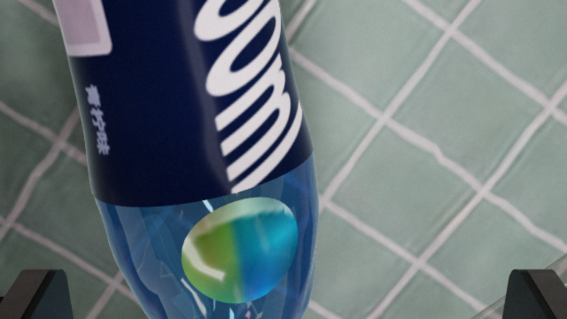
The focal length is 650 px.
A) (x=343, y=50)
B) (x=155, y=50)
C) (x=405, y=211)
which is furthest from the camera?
(x=405, y=211)

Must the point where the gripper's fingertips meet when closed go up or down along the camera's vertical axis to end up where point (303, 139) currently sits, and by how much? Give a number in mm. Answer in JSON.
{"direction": "up", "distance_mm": 33}

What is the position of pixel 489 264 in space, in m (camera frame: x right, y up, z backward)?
(0.083, -0.042, -0.261)

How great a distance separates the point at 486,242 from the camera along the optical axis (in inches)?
10.18

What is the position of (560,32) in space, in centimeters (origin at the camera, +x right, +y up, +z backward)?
(10.1, 4.6, -23.7)

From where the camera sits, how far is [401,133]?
247 millimetres

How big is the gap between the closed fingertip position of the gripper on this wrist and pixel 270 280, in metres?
0.06

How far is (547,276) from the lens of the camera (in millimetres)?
119

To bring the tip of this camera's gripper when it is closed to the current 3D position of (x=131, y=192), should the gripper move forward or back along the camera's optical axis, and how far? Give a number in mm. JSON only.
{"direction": "forward", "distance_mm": 48}

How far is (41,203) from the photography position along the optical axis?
0.26 m

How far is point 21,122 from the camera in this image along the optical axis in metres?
0.25

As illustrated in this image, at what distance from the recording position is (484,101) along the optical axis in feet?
0.80

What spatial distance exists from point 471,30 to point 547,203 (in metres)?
0.07

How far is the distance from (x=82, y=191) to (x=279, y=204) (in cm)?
10.1

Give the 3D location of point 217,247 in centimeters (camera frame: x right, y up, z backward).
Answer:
(-1.9, -2.5, -18.3)

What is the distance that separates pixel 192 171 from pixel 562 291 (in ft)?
0.32

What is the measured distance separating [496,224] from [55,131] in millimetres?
174

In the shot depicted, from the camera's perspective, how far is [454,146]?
0.815 feet

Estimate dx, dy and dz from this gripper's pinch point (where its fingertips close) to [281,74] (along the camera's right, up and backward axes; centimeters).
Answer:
(-0.2, 5.1, -5.6)

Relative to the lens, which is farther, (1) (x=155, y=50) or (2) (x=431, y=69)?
(2) (x=431, y=69)

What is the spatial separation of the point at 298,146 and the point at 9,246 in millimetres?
137

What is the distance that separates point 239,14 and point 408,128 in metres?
0.10

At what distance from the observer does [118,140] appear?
18.0cm

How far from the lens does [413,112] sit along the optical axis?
9.63 inches

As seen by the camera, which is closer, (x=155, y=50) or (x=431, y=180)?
(x=155, y=50)

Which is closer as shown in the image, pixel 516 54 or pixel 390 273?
pixel 516 54

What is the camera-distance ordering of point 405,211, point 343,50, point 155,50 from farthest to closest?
point 405,211 → point 343,50 → point 155,50
